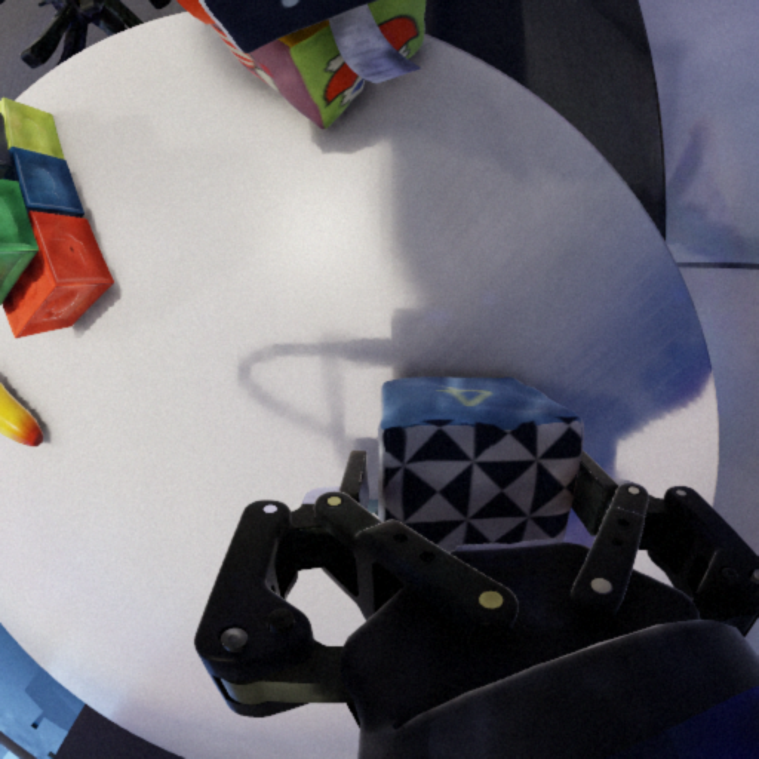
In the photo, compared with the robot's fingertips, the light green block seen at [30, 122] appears higher.
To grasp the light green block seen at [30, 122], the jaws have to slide left.
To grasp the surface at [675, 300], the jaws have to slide right.
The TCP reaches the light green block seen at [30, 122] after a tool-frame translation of 28.1 centimeters left, 21.2 centimeters up and 2.1 centimeters forward.
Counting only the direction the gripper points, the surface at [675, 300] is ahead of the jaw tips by 5.1 centimeters.
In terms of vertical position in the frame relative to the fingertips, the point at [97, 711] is further down.
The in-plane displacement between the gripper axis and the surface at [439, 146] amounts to 0.8 centimeters left and 15.1 centimeters up.
